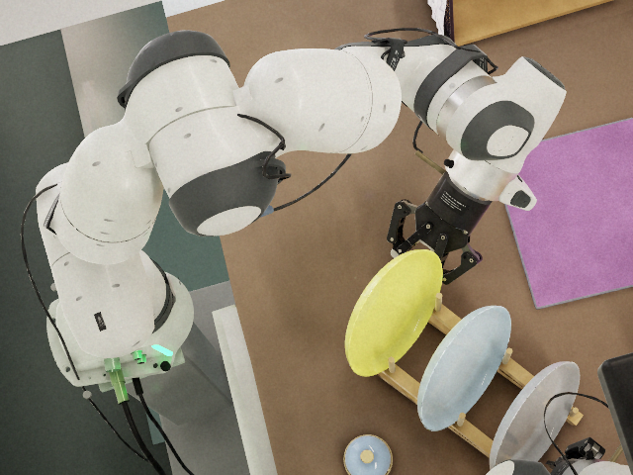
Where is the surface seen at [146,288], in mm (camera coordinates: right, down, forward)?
(-209, 63, 1454)

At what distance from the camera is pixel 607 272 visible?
1668 mm

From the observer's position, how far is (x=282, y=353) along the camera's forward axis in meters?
1.675

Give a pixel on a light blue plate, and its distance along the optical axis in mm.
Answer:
[468,361], 1548 mm

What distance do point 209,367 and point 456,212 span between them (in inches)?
30.43

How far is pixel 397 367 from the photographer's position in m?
1.580

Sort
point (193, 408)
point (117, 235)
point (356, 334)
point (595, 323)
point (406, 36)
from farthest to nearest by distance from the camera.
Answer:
1. point (193, 408)
2. point (406, 36)
3. point (595, 323)
4. point (356, 334)
5. point (117, 235)

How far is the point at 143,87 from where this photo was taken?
1.207m

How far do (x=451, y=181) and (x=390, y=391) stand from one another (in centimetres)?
31.3

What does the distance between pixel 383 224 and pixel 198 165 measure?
59.3cm

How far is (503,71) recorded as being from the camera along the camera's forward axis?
5.801ft

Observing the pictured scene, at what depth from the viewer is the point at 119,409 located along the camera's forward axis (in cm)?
243.3

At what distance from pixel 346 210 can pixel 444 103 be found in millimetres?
341

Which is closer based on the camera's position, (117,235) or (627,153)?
(117,235)

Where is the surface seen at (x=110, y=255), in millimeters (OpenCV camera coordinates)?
(-232, 21, 1325)

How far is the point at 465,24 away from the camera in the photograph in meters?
1.776

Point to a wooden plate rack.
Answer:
(399, 383)

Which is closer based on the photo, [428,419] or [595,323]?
[428,419]

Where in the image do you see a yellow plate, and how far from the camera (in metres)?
(402,294), 1.536 metres

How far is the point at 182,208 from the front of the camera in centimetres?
117.5
